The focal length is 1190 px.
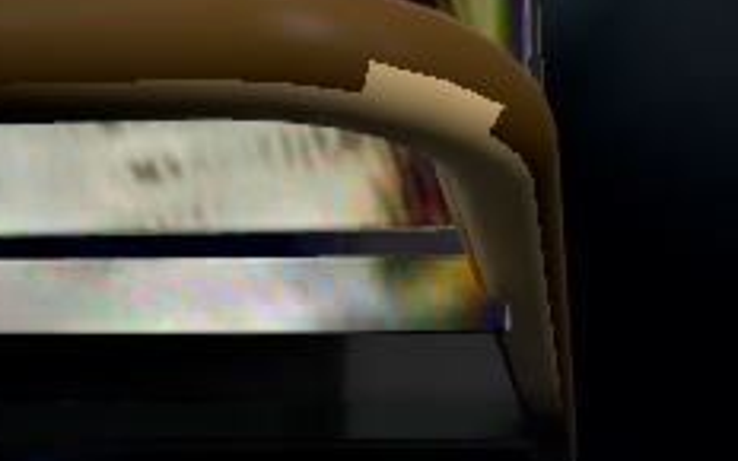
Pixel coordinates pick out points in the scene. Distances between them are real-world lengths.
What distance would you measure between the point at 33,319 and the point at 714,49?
648 millimetres

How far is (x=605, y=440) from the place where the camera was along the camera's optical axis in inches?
30.53

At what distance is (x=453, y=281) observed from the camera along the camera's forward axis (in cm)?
29.1

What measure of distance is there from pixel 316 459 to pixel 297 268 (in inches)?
20.74

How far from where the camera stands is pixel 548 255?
258 millimetres

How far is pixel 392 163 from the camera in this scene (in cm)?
30.4

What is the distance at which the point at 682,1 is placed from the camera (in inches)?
33.74

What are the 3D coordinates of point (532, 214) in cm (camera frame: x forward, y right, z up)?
(22.4, 3.1, 0.3)

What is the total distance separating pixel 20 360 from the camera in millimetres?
630

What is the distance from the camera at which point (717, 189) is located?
2.660 ft

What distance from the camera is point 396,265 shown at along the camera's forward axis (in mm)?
295

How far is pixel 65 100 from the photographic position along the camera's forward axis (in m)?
0.176

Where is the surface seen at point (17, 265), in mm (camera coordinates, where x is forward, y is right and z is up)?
(314, -87, -8)

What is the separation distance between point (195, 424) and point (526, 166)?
0.422 metres

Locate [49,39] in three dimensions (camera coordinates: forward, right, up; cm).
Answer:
(17.2, -4.4, 2.7)
